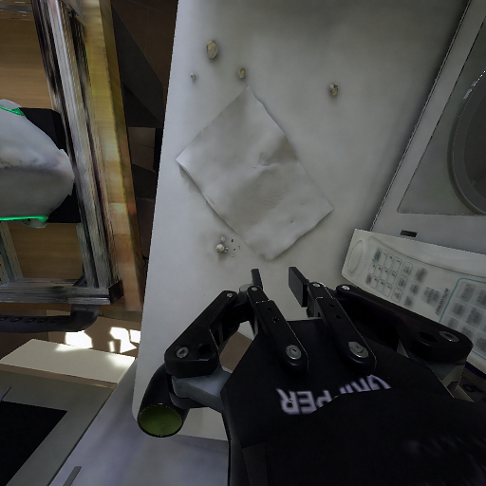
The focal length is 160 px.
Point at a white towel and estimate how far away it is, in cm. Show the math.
Position in the image: (231, 160)
Opposite edges: (211, 121), (299, 237)
Size in the image = sqrt((299 - 211)^2 + (237 - 121)^2) = 146 px
True size ≈ 27.4 cm
Depth = focal length * true size / size in the image = 160 * 27.4 / 146 = 30.0 cm
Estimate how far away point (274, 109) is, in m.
0.291
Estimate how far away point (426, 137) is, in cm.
26.5
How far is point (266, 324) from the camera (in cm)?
8.0
